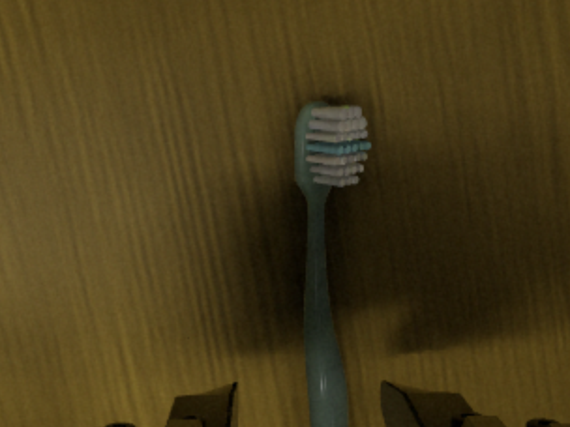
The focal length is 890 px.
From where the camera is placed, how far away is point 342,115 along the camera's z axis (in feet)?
0.746

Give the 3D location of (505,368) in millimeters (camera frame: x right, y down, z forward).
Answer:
(63, 45, 261)

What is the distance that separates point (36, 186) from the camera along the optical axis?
248 mm

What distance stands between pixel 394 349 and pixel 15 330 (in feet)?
0.364

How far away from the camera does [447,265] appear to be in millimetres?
254

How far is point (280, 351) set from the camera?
258mm

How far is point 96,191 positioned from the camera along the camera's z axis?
9.78 inches

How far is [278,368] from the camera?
25.9cm

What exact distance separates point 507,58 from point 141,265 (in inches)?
4.55

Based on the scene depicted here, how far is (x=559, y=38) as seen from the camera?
24.3 cm

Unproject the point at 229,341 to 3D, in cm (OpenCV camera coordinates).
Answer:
(-1.6, 3.8, 25.8)

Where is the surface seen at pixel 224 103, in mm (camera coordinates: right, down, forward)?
(-17, -30, 245)

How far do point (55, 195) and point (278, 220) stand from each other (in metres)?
0.064

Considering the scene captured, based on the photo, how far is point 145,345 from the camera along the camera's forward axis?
0.257 metres

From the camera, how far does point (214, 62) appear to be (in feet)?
0.795
